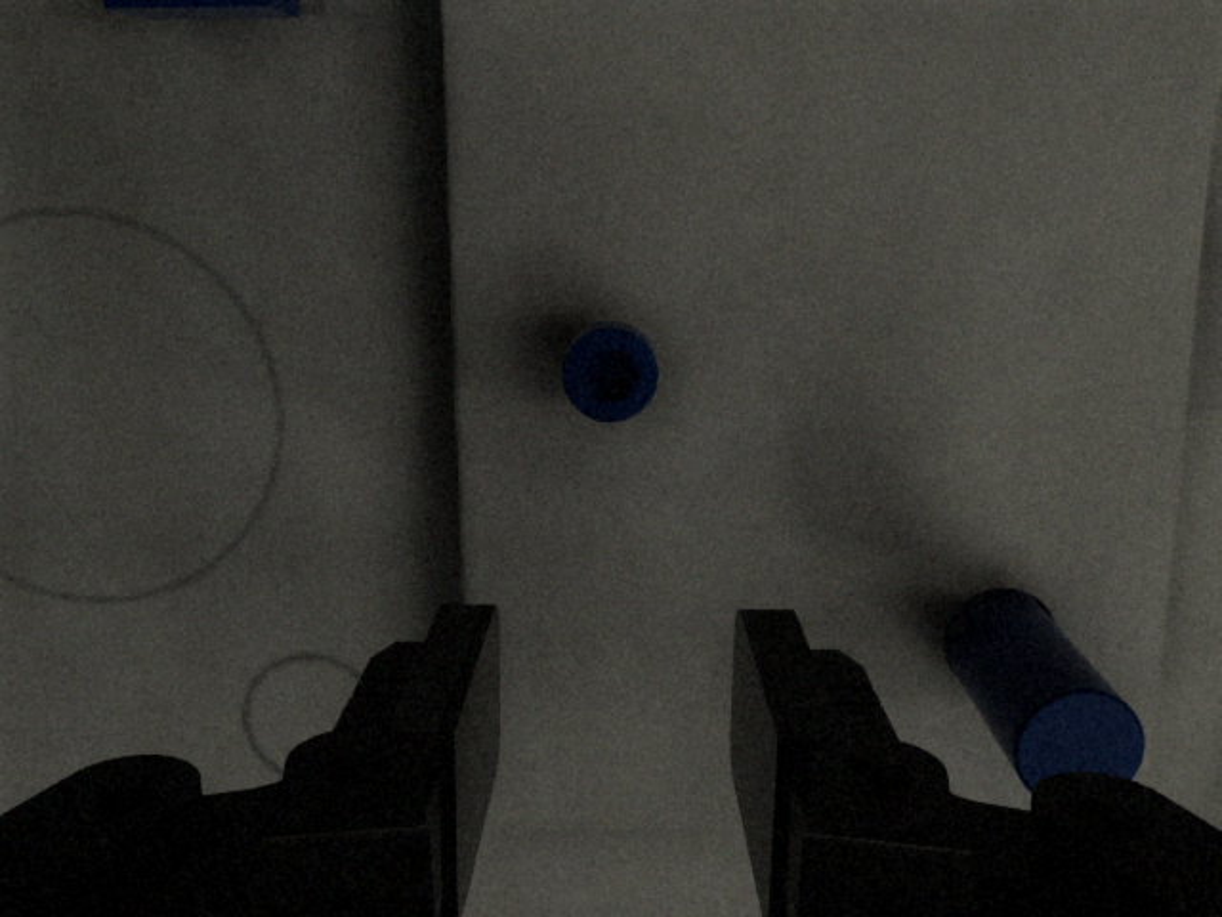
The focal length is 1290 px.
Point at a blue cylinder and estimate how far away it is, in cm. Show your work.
Pixel: (1056, 688)
Endpoints: (987, 727), (1091, 663)
Size in pixels = sqrt((1091 - 987)^2 + (727 - 663)^2) = 122 px
Actual size: about 1.6 cm
Depth = focal length * actual size / size in pixels = 1290 * 1.6 / 122 = 16.9 cm
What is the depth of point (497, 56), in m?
0.176
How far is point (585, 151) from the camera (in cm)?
17.8
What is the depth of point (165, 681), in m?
0.213
